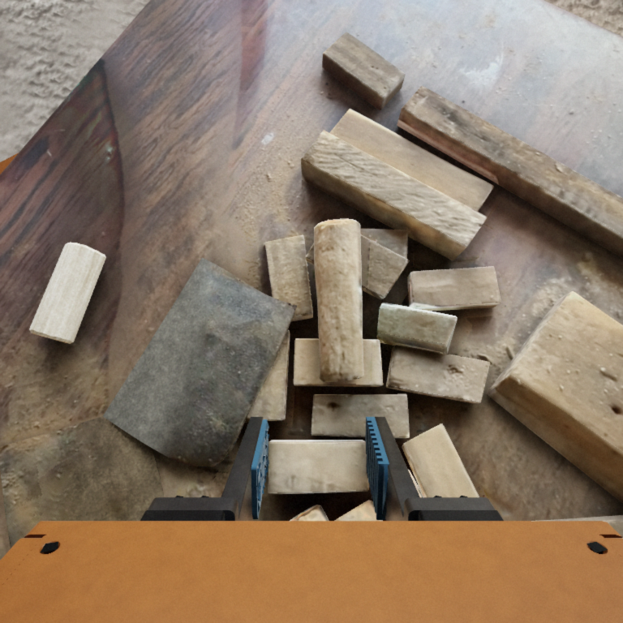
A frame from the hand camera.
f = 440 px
Prompt: The long wooden cylinder at pixel x=332, y=235 width in inches?
Response: 0.8 in

Prompt: I need to know which is nearer the camera, the long wooden bar at pixel x=586, y=198 or the long wooden cylinder at pixel x=332, y=235.
Response: the long wooden cylinder

Prompt: Which of the two, the sawn block at pixel x=389, y=190 or the long wooden cylinder at pixel x=332, y=235, is bigger when measured along its longest axis?
Response: the sawn block

Prompt: How wide is the sawn block at pixel x=389, y=190, for grasping purposes in inches?
Response: 1.1 in

